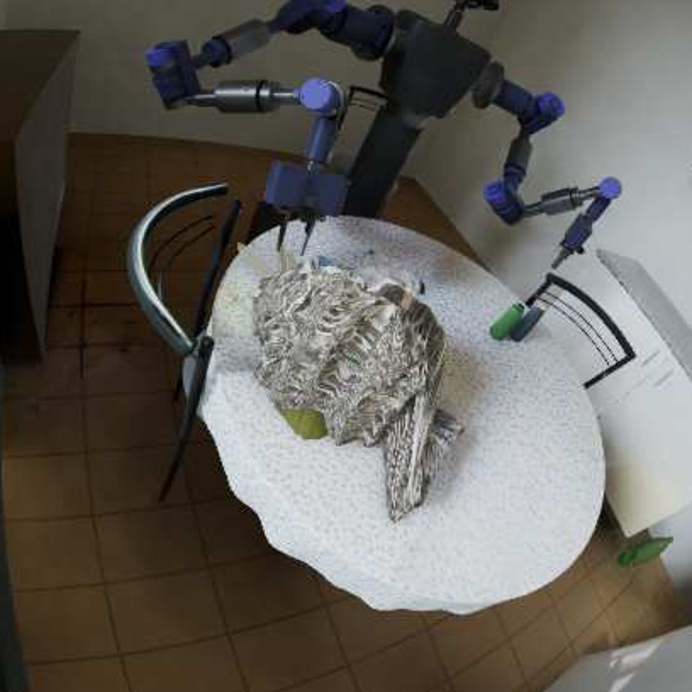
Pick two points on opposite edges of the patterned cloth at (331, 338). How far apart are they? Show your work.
True span ≈ 40.8 cm
Edges: (267, 276), (449, 451)
Apparent span = sqrt((449 - 267)^2 + (451 - 276)^2) = 252 px
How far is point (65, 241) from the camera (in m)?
1.696
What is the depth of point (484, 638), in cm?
120.3
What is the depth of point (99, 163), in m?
2.163
